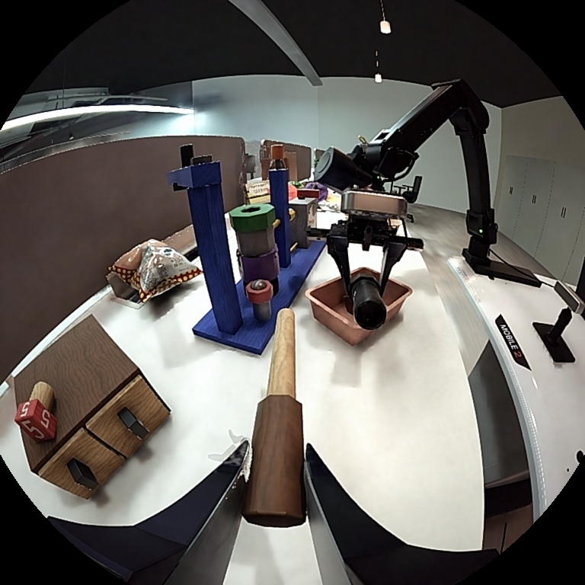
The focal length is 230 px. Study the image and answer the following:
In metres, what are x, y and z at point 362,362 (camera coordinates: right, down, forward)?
(0.087, 0.088, 0.268)

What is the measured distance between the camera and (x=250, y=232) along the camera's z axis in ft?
0.99

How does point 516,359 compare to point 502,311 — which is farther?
point 502,311

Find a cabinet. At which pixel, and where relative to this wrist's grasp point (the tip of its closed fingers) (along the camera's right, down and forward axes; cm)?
(109, 414), offset (-15.1, 3.8, 5.3)

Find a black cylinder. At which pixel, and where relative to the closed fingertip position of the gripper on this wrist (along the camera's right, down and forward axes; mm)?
(372, 310), offset (98, -47, 174)

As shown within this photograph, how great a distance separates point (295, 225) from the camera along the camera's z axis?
51.0 centimetres

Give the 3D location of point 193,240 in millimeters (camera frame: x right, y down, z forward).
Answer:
(-303, -160, 650)

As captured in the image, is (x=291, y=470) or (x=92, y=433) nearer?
(x=291, y=470)

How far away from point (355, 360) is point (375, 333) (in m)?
0.06

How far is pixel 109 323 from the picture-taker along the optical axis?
0.34m

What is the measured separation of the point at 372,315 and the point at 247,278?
7.56 inches

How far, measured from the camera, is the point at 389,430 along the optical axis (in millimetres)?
189

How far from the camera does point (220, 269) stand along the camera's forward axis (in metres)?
0.24

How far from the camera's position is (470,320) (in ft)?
4.51

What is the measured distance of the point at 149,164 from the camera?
0.45 metres

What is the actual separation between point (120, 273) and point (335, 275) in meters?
0.45

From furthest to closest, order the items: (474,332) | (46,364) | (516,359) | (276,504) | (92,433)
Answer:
(474,332) → (516,359) → (46,364) → (92,433) → (276,504)

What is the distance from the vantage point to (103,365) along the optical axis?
6.46 inches

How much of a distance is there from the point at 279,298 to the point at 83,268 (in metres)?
0.43
